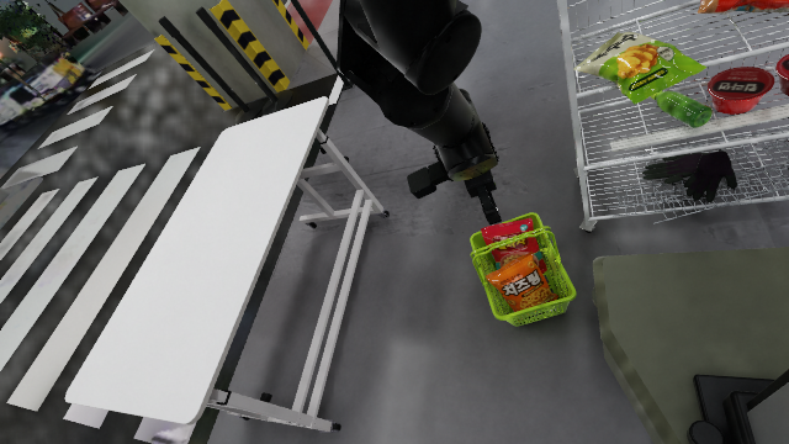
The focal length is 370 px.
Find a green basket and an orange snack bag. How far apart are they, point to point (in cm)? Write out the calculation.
Green basket: pixel (533, 311), depth ≈ 114.3 cm
Orange snack bag: pixel (511, 280), depth ≈ 123.7 cm
Difference in the image plane ≈ 8.8 cm
Depth difference = 123.7 - 114.3 = 9.4 cm
Straight-line distance = sqrt(difference in the image plane^2 + depth difference^2) = sqrt(8.8^2 + 9.4^2) = 12.9 cm
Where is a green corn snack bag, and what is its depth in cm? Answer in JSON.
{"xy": [645, 69], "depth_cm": 82.5}
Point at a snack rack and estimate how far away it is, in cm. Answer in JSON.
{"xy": [565, 24], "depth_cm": 79.7}
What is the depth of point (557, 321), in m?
1.263
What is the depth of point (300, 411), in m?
1.212
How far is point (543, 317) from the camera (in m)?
1.264
